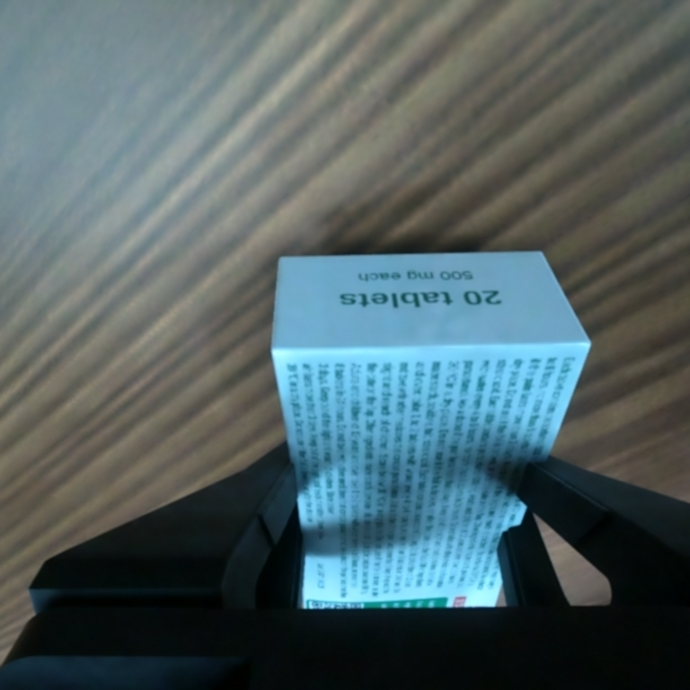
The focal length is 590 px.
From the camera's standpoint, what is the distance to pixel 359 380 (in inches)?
3.71

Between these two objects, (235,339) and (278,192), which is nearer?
(278,192)

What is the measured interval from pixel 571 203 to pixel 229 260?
69 millimetres

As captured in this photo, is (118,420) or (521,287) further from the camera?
(118,420)

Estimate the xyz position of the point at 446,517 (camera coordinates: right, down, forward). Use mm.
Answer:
(21, 35, 119)

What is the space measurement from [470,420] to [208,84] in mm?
72

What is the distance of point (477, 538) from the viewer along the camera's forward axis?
12.6 cm

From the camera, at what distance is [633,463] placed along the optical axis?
168 mm

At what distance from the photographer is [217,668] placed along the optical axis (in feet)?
0.177

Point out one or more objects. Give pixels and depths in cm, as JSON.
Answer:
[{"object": "white box", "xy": [428, 504], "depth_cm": 11.6}]

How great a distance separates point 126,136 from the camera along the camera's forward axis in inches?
4.10

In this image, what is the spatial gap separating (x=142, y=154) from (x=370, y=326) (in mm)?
53

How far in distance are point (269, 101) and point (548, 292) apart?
58mm

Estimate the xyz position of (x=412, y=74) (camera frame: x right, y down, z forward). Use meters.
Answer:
(0.011, -0.045, 0.097)

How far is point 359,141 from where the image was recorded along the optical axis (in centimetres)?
10.5

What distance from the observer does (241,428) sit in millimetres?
157

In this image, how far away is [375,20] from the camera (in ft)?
0.302

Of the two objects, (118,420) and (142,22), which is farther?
(118,420)
